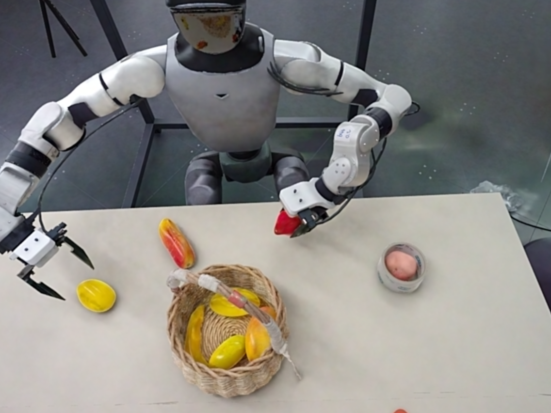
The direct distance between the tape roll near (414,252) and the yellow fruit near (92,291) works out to 0.610 metres.
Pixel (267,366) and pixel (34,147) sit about 0.534 metres from each other.
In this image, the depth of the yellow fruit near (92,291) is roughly 0.734 metres.
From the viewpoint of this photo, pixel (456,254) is 0.791 metres away.
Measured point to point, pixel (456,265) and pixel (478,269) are 0.040 metres apart.
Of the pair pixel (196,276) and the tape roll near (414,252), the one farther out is the tape roll near (414,252).
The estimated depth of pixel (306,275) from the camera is 0.784 metres.
